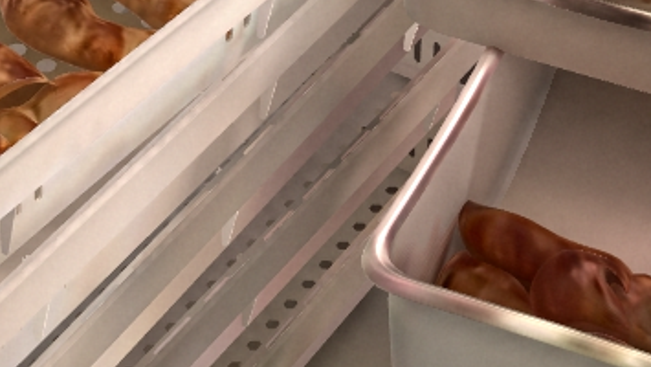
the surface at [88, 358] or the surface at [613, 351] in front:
surface at [613, 351]
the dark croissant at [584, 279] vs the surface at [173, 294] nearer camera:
dark croissant at [584, 279]
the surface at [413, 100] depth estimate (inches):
42.3
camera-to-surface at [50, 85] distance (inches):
35.1
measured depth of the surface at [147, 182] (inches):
35.0
